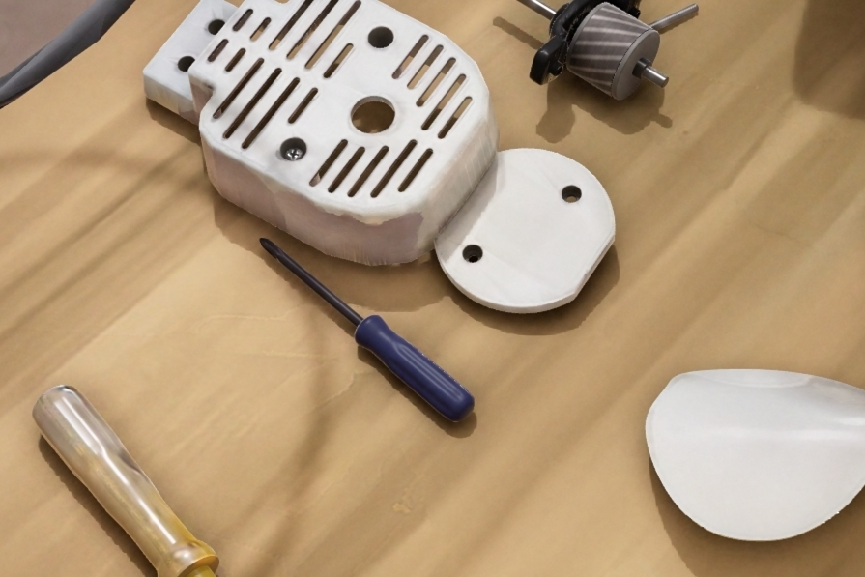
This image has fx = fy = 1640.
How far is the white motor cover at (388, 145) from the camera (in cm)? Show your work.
Actual size ~ 15.4 cm
Edges: (176, 29), (599, 261)
Size in pixels = sqrt((599 - 176)**2 + (261 - 29)**2) = 482 px
Distance from the camera = focal length * actual size / size in pixels = 1640 * 15.4 / 482 = 52.4 cm
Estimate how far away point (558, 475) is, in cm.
45.6
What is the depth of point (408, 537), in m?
0.445
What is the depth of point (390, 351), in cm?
46.5
